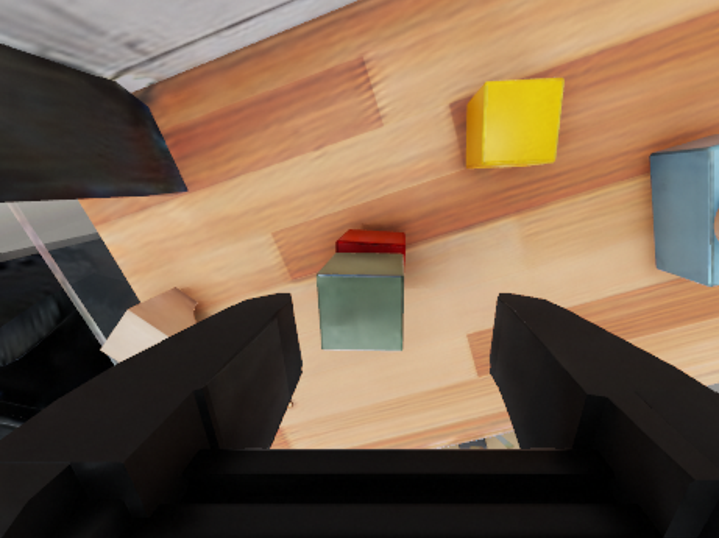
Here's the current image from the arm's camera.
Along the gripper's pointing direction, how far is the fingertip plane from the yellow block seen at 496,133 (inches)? About 2.0 inches.
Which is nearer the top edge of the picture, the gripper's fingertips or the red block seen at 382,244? The red block seen at 382,244.
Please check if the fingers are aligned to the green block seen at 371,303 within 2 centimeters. Yes.
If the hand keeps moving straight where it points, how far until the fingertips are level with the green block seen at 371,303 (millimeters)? About 19 millimeters.
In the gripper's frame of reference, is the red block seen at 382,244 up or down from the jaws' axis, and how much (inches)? Up 0.4 inches.
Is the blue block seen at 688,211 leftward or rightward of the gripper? Right.
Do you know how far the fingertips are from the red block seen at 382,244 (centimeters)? About 5.0 centimeters.
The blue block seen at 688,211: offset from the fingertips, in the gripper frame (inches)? Right 5.0 inches, up 0.9 inches, forward 2.3 inches.
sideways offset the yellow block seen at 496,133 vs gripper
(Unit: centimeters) Right 3.7 centimeters.
